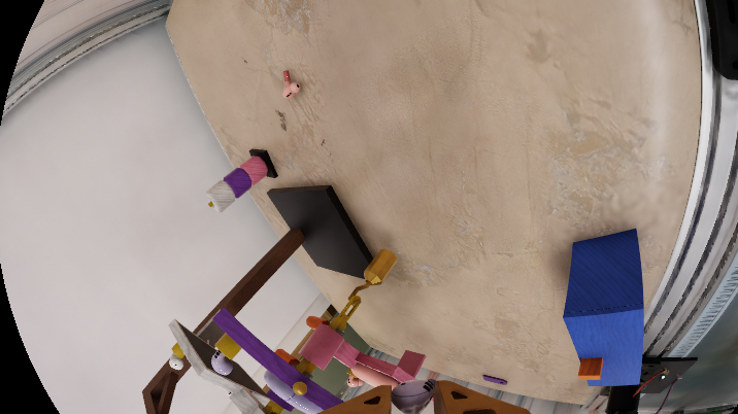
<question>how much up/down does the arm need to go, in the end effector's frame, to face the pink cylinder located at x=257, y=172 straight on</question>
<answer>Up: 19 mm.</answer>
<question>How far does the hand need to go straight ahead to be even with the stand located at x=333, y=226?</question>
<answer>Roughly 310 mm.</answer>
<question>Would a move to the left bring the gripper in line with the pink cylinder located at x=257, y=172?</question>
<answer>Yep.</answer>
<question>Give the horizontal offset in the image from the fingertips to the purple cylinder located at x=236, y=180.</question>
<answer>Left: 248 mm.</answer>
<question>How much reach is still needed along the approach axis to get level with the purple cylinder located at x=236, y=180?</question>
<answer>Roughly 300 mm.</answer>
<question>Would the gripper still be short of the pink cylinder located at x=257, y=172 after advancing 190 mm in the direction it points?</question>
<answer>Yep.</answer>
<question>In order to align with the stand located at x=333, y=226, should the arm translate left or right?</question>
<answer>Left.</answer>
<question>Along the tool's pointing axis, how far past the tip is the blue block located at x=610, y=267?</question>
<answer>Roughly 86 mm.</answer>
